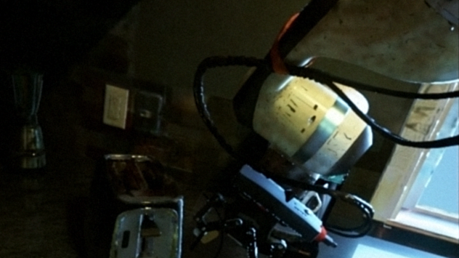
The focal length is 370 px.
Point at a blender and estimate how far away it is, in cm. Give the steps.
Location: (19, 149)
Endpoints: (25, 127), (25, 173)
Apparent size = 173 − 127 = 46 px
True size ≈ 13.2 cm
Distance from the camera = focal length × true size / apparent size = 370 × 13.2 / 46 = 106.2 cm
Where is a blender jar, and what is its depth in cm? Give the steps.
Location: (25, 97)
Endpoints: (22, 63), (22, 127)
Apparent size = 127 − 63 = 64 px
True size ≈ 16.7 cm
Distance from the camera = focal length × true size / apparent size = 370 × 16.7 / 64 = 96.5 cm
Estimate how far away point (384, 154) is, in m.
0.95
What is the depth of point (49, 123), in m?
1.21
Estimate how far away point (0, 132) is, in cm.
115.3
